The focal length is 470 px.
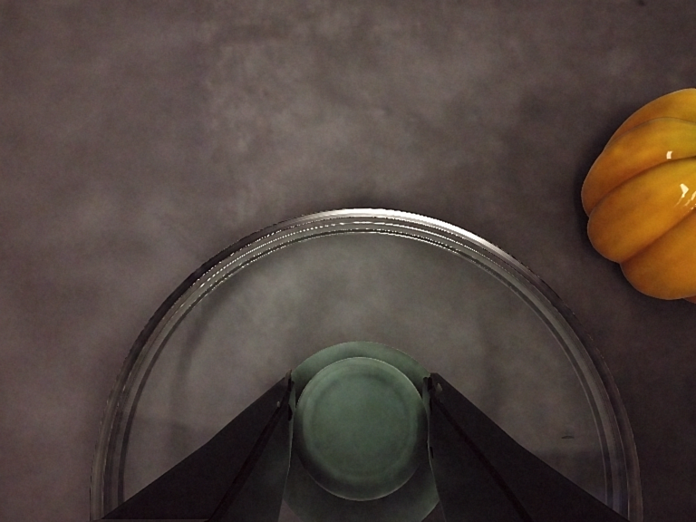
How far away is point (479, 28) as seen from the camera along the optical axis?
256 millimetres

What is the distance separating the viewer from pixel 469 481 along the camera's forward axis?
0.281 feet

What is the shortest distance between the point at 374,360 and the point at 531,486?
4.4 cm

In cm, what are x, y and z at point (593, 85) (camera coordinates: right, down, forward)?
(12.4, -8.9, 23.9)

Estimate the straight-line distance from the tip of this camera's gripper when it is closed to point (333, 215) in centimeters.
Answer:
7.2

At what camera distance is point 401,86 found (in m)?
0.241

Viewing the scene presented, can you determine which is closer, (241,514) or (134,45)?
(241,514)

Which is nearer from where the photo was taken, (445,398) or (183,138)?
(445,398)

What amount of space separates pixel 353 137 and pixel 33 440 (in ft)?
0.596

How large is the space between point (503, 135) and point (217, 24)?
16.5 cm

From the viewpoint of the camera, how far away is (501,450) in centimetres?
8.6

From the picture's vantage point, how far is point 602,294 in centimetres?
19.6

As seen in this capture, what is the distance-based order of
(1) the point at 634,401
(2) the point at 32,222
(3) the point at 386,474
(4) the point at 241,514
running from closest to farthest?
(4) the point at 241,514 < (3) the point at 386,474 < (1) the point at 634,401 < (2) the point at 32,222

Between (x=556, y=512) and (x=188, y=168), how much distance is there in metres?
0.202

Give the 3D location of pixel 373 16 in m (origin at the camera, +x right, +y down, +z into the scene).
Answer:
(0.014, -0.134, 0.260)

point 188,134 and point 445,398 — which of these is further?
point 188,134

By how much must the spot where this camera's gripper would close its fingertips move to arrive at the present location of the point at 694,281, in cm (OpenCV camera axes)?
(11.6, -2.9, 3.8)

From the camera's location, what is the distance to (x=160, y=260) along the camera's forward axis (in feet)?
0.669

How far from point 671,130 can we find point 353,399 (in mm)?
146

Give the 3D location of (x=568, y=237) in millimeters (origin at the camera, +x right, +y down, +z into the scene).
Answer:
(96, -10, 206)

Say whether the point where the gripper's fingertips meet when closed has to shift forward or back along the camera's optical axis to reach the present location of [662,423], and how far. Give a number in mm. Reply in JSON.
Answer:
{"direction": "forward", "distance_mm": 51}

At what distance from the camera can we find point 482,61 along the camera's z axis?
0.247m

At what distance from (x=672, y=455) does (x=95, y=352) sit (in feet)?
0.725

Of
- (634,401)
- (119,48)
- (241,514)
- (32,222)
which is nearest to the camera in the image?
(241,514)

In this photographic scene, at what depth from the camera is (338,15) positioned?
26.1 cm

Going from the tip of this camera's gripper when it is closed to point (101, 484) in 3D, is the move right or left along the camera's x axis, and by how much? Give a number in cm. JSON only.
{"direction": "left", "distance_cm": 7.4}

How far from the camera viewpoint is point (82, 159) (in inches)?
8.86
